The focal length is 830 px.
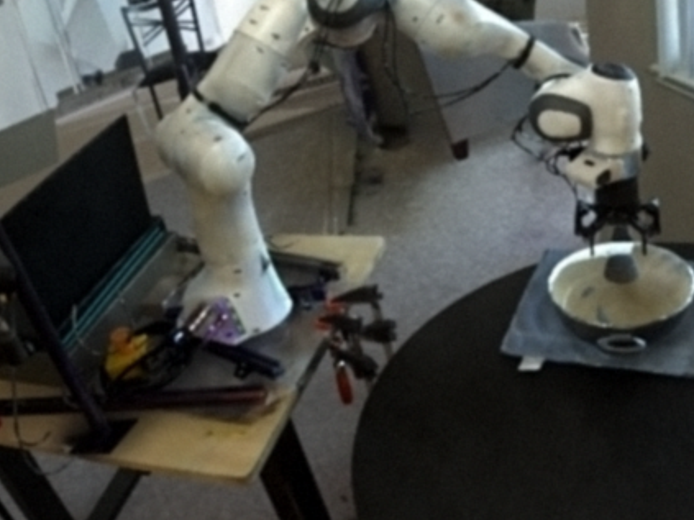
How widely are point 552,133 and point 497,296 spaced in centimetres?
43.0

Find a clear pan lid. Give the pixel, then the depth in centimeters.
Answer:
[578,284], 143.7 centimeters

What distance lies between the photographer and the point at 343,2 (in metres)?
1.24

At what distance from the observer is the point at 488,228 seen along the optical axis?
3.27 m

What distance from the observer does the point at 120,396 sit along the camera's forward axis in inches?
57.15

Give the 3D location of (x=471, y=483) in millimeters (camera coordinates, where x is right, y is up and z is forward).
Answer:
(186, -339, 1225)

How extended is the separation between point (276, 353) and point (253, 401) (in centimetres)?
13.7

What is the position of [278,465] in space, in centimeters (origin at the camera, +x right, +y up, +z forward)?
(-12.9, -36.6, 147.4)

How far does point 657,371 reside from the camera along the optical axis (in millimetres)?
1332

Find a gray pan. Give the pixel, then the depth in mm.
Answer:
(614, 340), 1307 mm

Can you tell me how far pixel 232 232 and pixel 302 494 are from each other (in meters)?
0.53

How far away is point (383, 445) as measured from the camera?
1.34 metres

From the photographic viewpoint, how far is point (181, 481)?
244.5cm

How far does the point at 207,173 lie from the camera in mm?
1258

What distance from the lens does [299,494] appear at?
1548 millimetres
